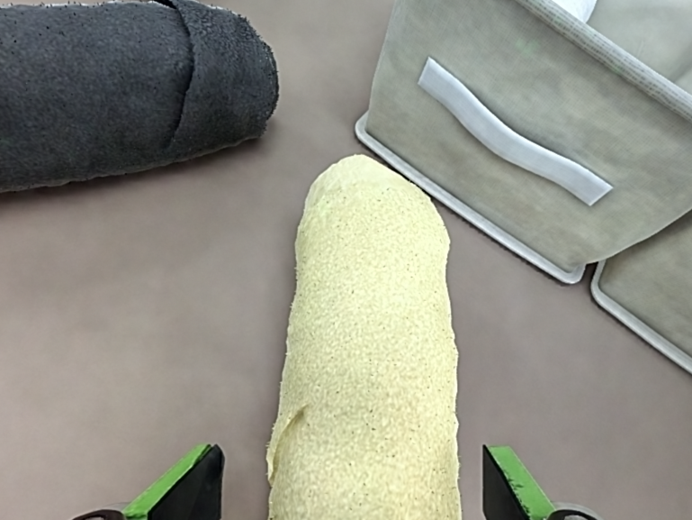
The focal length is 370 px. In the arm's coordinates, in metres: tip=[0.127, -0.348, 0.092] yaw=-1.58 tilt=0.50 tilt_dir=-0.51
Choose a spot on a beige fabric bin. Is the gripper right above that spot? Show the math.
Beige fabric bin: at (606, 141)
Spot straight below the gripper: (332, 457)
Error right in the picture ≈ 0.124 m
Error up in the picture ≈ 0.153 m
Picture right, in the arm's axes = (cos(yaw), sin(yaw)) = (cos(-1.58), sin(-1.58)) = (-0.009, -1.000)
Picture up, in the arm's axes = (-sin(yaw), cos(yaw)) = (1.000, -0.009)
Move = error right × picture right + error up × picture up = 0.124 × (-0.009, -1.000) + 0.153 × (1.000, -0.009) = (0.152, -0.125) m
Target = tip + move = (0.127, -0.348) + (0.152, -0.125) = (0.279, -0.473) m
Length of the move = √(0.152² + (-0.125)²) = 0.197 m
Lined up (within 0.02 m)? 0.197 ≥ 0.02, so no
